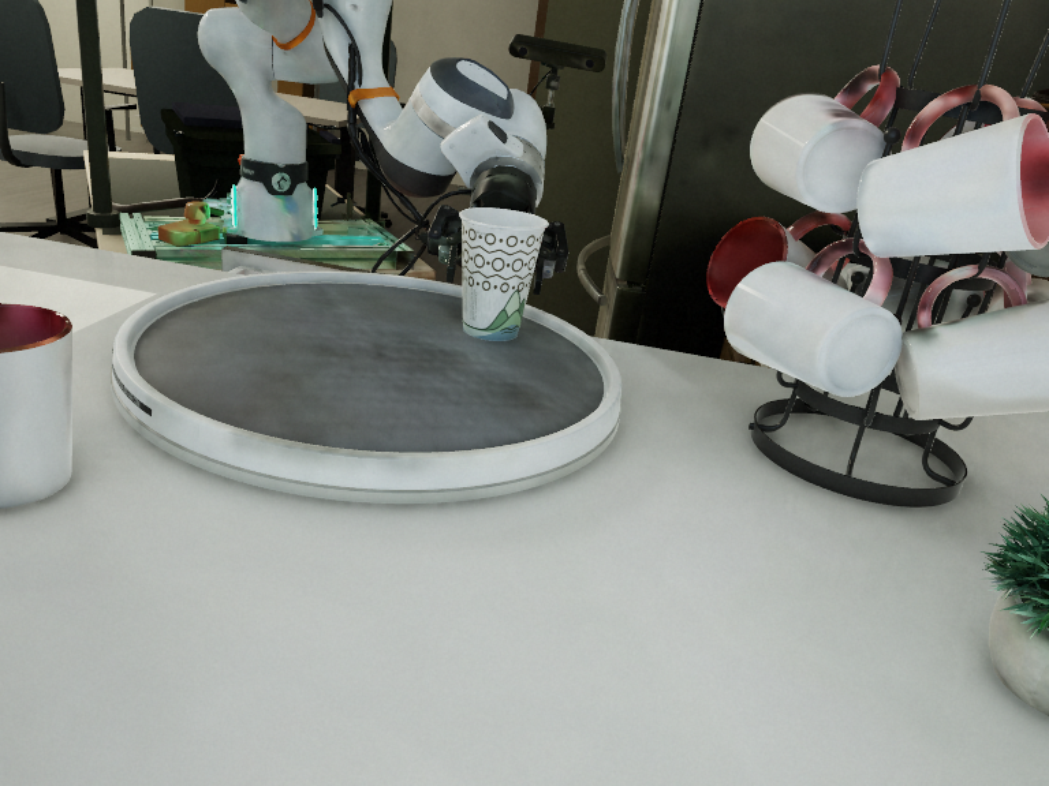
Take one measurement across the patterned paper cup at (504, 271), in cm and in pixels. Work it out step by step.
Physical size ≈ 14.1 cm
Opposite edges: (504, 209), (504, 340)
Size in the image = 340 − 209 = 131 px
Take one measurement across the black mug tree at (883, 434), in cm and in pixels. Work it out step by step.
Physical size ≈ 18.2 cm
Opposite edges: (756, 409), (952, 448)
Size in the image = √((952 − 756)² + (448 − 409)²) = 200 px
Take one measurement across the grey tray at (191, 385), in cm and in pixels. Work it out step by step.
Physical size ≈ 41.2 cm
Opposite edges: (110, 369), (621, 405)
Size in the image = √((621 − 110)² + (405 − 369)²) = 512 px
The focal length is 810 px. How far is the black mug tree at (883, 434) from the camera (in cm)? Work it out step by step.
Distance = focal length × physical size ÷ size in the image = 810 × 18.2 ÷ 200 = 73.7 cm
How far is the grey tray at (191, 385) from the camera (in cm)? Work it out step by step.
Distance = focal length × physical size ÷ size in the image = 810 × 41.2 ÷ 512 = 65.2 cm
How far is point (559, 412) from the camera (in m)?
0.69
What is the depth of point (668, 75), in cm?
165.8
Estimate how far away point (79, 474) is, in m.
0.55
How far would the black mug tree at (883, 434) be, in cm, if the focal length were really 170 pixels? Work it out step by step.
Distance = focal length × physical size ÷ size in the image = 170 × 18.2 ÷ 200 = 15.5 cm
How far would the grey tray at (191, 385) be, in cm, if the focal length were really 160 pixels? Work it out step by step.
Distance = focal length × physical size ÷ size in the image = 160 × 41.2 ÷ 512 = 12.9 cm
